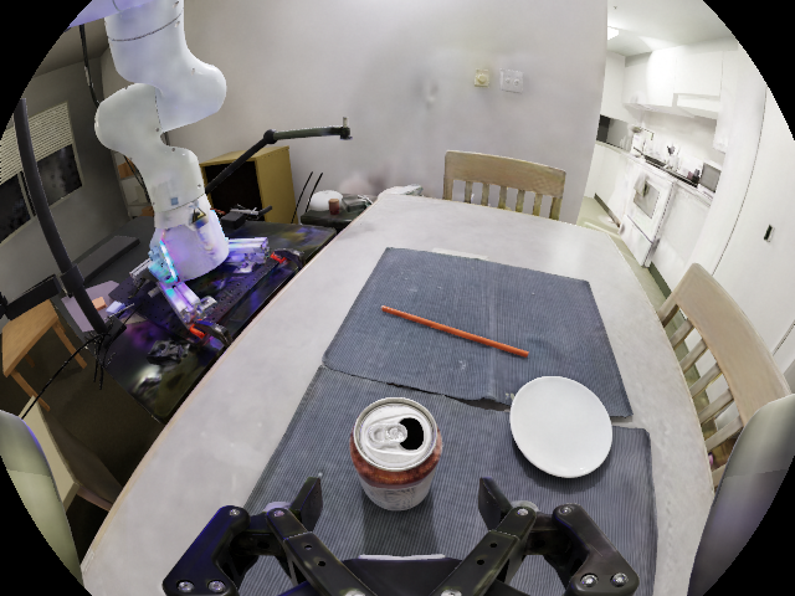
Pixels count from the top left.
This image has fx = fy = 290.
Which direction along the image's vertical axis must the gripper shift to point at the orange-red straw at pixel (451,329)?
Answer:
up
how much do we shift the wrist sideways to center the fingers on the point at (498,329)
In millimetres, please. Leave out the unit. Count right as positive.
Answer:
+151
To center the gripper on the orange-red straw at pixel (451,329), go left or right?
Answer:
right
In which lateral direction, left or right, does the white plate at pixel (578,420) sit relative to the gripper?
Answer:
right
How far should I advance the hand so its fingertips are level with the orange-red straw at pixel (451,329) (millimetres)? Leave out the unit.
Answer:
259
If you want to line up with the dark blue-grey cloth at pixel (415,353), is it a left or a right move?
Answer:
right
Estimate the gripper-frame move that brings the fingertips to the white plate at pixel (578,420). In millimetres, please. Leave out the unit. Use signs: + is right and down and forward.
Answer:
+218, +26, +147
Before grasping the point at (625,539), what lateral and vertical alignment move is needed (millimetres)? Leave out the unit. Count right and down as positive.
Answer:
+238, +143
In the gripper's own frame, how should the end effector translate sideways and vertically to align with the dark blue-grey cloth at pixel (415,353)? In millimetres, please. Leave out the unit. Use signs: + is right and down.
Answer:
+23, -58
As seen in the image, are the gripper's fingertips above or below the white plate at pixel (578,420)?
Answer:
below
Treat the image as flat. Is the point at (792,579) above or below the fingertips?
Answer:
below
